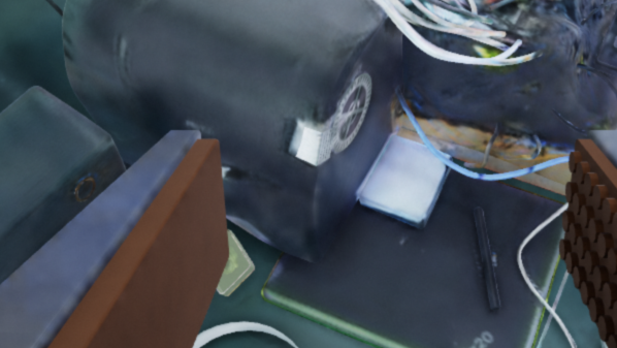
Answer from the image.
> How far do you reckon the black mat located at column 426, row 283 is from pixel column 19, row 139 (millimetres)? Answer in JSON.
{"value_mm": 352}
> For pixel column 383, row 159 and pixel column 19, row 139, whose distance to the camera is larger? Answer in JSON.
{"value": "pixel column 383, row 159"}
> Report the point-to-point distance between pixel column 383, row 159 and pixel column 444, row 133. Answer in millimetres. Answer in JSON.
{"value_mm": 71}
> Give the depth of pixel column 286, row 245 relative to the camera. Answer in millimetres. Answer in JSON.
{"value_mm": 620}
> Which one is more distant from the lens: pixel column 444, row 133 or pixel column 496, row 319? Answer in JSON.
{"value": "pixel column 444, row 133"}
